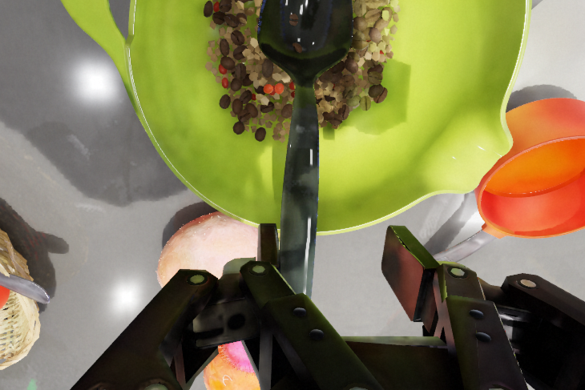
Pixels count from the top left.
Considering the orange-red measuring cup near x=549, y=186 and the dark spoon near x=320, y=34, the one nearest the gripper tips turns out to be the dark spoon.
Counting only the direction the gripper points, the metal fork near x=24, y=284 is ahead of the jaw tips by 9.9 cm.
Seen from the wrist camera, the metal fork sits off the gripper axis vertically, at 8.1 cm down.
The up/down offset of the spot at x=25, y=295 from the tool axis, in the gripper's frame, is 9.1 cm down.
The approach-axis offset between the TCP and the spot at x=501, y=154 is 7.0 cm.
To center on the metal fork, the arm must translate left.
To be level with the spot at x=260, y=219, the gripper must still advance 6.9 cm.
